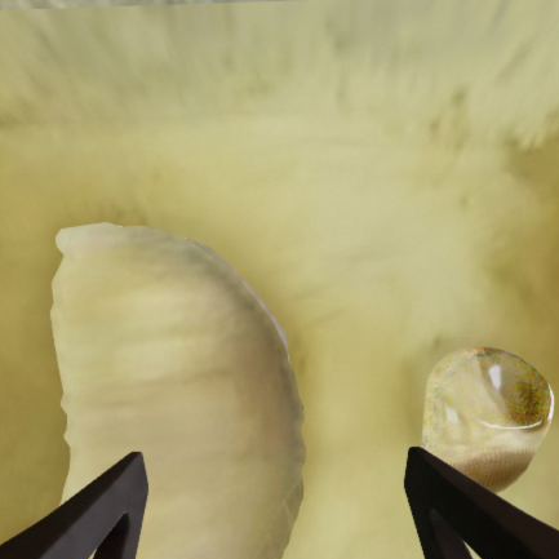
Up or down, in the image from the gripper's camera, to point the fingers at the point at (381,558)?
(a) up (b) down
(b) down
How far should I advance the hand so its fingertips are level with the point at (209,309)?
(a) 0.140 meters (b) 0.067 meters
(b) 0.067 meters
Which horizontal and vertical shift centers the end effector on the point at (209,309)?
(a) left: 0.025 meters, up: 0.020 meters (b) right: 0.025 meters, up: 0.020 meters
(a) left: 0.025 meters, up: 0.020 meters
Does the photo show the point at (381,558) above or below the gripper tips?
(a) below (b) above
(a) below
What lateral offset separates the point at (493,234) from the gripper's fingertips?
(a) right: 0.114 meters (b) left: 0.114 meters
(a) right: 0.114 meters
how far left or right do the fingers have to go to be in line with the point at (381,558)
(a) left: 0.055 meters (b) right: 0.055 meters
(b) right: 0.055 meters
